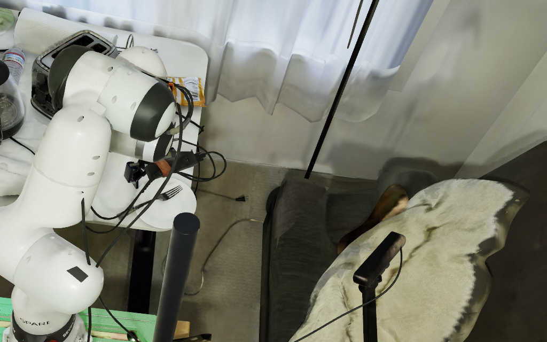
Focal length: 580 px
Input: What's the depth to the spot at <379, 213>?
Output: Roughly 1.90 m.
Input: is the spot at <43, 151> closer than 2 m to the camera
Output: Yes
Input: Please verify whether the lens is less than 2 m from the spot at <139, 68>.
Output: Yes
